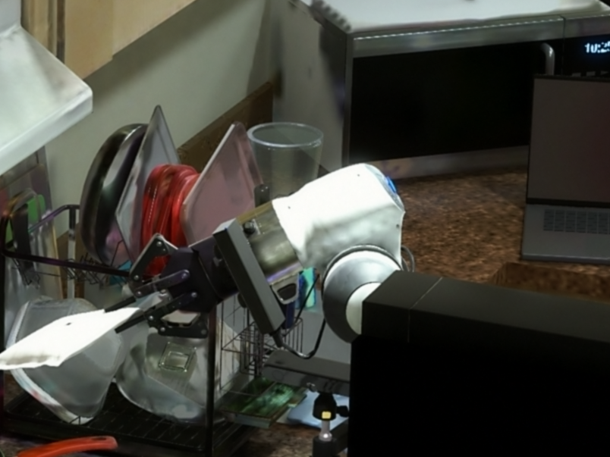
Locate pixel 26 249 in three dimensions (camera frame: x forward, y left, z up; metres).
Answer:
(5.950, 0.425, -0.032)

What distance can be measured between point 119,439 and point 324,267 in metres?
1.53

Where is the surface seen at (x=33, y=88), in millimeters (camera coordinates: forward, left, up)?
(5414, 376, 195)

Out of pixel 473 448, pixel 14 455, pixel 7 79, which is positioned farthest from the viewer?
pixel 14 455

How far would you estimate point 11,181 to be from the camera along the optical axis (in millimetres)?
6089

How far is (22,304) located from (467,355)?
9.717ft

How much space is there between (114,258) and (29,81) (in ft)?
1.85

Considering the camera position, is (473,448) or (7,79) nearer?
(473,448)

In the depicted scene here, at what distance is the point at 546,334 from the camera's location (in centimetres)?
316.6

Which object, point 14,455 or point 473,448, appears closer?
point 473,448

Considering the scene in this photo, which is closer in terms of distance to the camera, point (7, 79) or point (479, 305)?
point (479, 305)

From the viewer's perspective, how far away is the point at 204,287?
4.48 metres

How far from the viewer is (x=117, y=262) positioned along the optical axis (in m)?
5.96

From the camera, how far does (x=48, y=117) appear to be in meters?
5.36

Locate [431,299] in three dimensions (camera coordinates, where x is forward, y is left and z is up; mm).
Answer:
(3226, -105, -59)

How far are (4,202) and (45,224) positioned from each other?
0.13m

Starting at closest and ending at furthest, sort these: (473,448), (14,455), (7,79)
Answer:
(473,448) → (7,79) → (14,455)

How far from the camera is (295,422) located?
613.2 cm

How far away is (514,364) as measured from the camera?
10.426ft

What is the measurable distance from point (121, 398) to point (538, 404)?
2.99 meters

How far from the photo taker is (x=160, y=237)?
447.0 centimetres

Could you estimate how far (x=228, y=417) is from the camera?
19.335 ft

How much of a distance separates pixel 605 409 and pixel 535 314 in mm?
108
